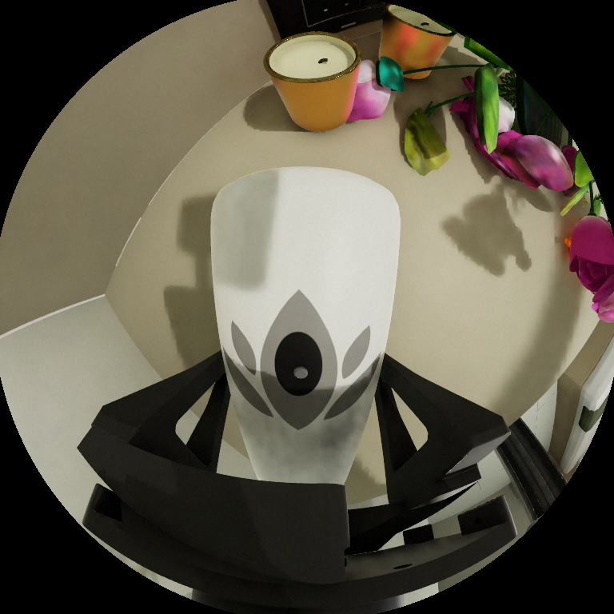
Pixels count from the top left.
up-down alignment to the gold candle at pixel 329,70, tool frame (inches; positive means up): 6.2
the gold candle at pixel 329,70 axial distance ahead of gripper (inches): 1.2
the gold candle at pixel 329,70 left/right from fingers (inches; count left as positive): -0.5
